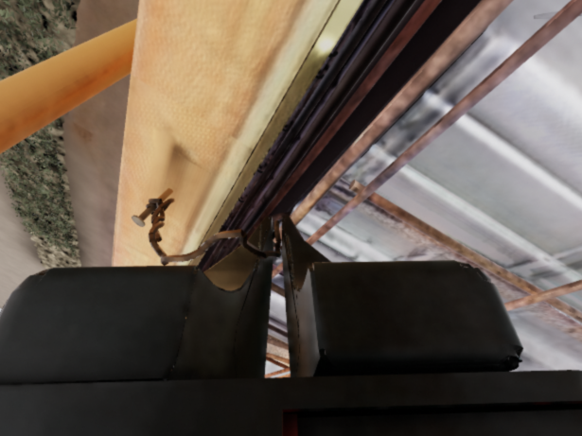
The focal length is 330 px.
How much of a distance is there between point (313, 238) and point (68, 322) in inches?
8.61

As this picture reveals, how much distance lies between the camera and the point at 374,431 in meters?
0.029

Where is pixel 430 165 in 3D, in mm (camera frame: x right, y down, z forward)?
(86, -34, 199)

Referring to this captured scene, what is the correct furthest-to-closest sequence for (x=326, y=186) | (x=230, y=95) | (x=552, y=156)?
1. (x=326, y=186)
2. (x=552, y=156)
3. (x=230, y=95)

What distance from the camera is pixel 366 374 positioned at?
1.34 inches

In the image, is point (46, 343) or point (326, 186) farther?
point (326, 186)

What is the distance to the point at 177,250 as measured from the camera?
0.181 metres

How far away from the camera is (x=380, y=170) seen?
215 millimetres

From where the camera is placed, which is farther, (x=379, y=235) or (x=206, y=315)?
(x=379, y=235)

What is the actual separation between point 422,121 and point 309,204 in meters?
0.106

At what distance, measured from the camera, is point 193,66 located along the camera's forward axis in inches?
3.55

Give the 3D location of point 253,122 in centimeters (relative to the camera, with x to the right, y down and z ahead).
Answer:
(-1.2, -3.0, 9.9)

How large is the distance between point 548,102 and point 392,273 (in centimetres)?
17.4

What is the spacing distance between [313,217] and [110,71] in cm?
37.5

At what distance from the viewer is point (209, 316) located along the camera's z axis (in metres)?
0.043

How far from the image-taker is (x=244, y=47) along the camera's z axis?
81mm

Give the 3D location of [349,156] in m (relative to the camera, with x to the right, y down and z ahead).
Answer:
(0.038, -0.041, 0.209)

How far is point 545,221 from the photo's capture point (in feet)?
0.671

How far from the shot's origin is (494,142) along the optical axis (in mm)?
175

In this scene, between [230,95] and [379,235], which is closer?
[230,95]

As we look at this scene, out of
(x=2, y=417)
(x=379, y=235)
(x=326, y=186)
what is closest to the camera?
(x=2, y=417)

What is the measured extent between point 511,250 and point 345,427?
257 millimetres

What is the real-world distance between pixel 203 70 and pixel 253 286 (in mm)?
61
